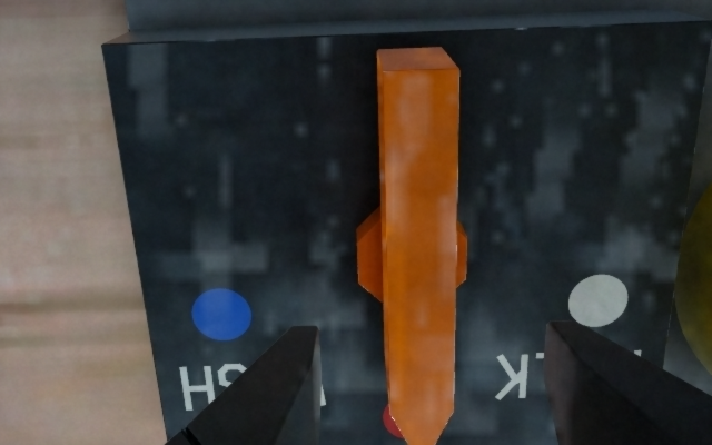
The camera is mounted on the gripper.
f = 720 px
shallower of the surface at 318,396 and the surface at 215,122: the surface at 318,396
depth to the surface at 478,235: 15.1 cm
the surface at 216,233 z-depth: 15.1 cm
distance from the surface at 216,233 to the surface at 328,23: 5.0 cm
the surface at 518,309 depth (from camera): 15.8 cm
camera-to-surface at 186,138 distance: 14.3 cm
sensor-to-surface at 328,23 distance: 15.2 cm
